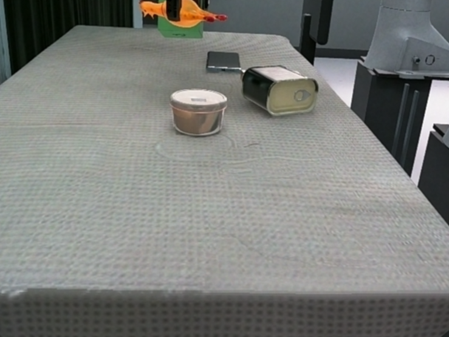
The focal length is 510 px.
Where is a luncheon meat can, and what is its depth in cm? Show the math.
Position in the image: (266, 90)
Opposite edges: (240, 90), (318, 90)
Size in the image = 318 - 240 = 78 px
Physical size ≈ 13.2 cm
Distance = focal length * physical size / size in the image = 510 * 13.2 / 78 = 86.3 cm
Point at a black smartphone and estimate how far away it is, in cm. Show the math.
Position in the image: (219, 61)
Opposite edges: (206, 60), (239, 62)
Size in the image = sqrt((239 - 206)^2 + (62 - 60)^2) = 33 px
Physical size ≈ 7.3 cm
Distance = focal length * physical size / size in the image = 510 * 7.3 / 33 = 112.8 cm
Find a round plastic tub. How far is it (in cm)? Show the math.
Position in the image: (213, 120)
Opposite edges: (173, 124), (222, 121)
Size in the image = sqrt((222 - 173)^2 + (124 - 121)^2) = 49 px
Physical size ≈ 7.0 cm
Distance = focal length * physical size / size in the image = 510 * 7.0 / 49 = 72.9 cm
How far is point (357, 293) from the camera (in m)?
0.432
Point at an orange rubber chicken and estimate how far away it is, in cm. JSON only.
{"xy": [187, 18], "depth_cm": 72.3}
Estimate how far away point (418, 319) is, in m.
0.446
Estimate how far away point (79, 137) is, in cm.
70.0
